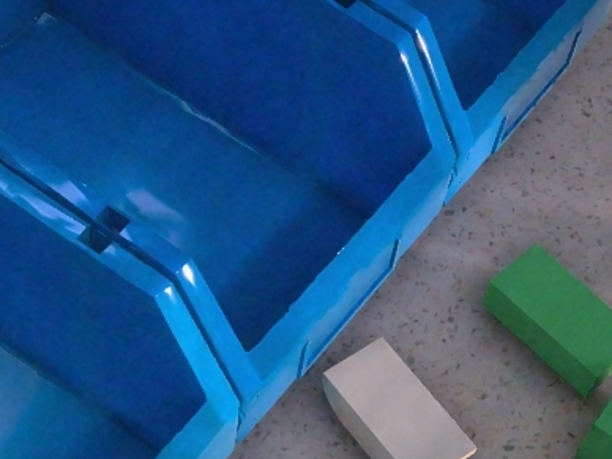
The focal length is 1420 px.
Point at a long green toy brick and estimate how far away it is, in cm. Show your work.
Location: (554, 333)
Edges: (531, 351), (586, 288)
Span in the image = sqrt((586 - 531)^2 + (351 - 288)^2) = 84 px
Physical span ≈ 3.7 cm
Distance from the camera = focal length * physical span / span in the image = 1420 * 3.7 / 84 = 62.5 cm
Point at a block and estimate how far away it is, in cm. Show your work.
Location: (403, 417)
Edges: (361, 444), (425, 389)
Span in the image = sqrt((425 - 361)^2 + (444 - 389)^2) = 84 px
Physical span ≈ 3.5 cm
Distance from the camera = focal length * physical span / span in the image = 1420 * 3.5 / 84 = 59.2 cm
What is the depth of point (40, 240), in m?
0.516
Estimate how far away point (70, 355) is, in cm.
57.3
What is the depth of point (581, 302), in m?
0.627
